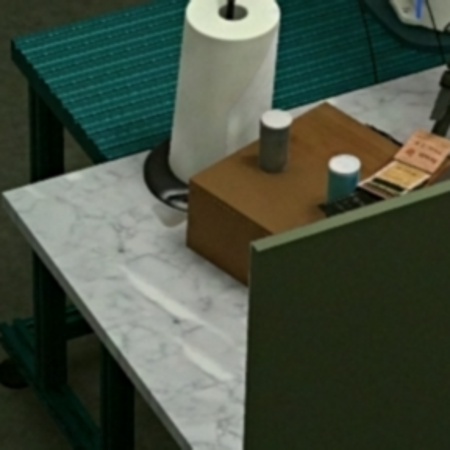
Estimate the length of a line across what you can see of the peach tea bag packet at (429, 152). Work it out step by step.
Actual size ≈ 6.3 cm
Edge pixels: (406, 143), (445, 158)
Size in the image = √((445 − 406)² + (158 − 143)²) = 42 px
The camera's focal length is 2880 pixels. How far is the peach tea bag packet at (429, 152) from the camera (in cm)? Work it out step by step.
Distance from the camera = focal length × actual size ÷ size in the image = 2880 × 6.3 ÷ 42 = 432.0 cm
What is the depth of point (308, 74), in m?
4.65
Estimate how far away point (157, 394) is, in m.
4.00
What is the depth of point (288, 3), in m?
4.79
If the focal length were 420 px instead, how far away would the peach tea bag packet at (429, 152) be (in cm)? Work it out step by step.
Distance from the camera = focal length × actual size ÷ size in the image = 420 × 6.3 ÷ 42 = 63.0 cm
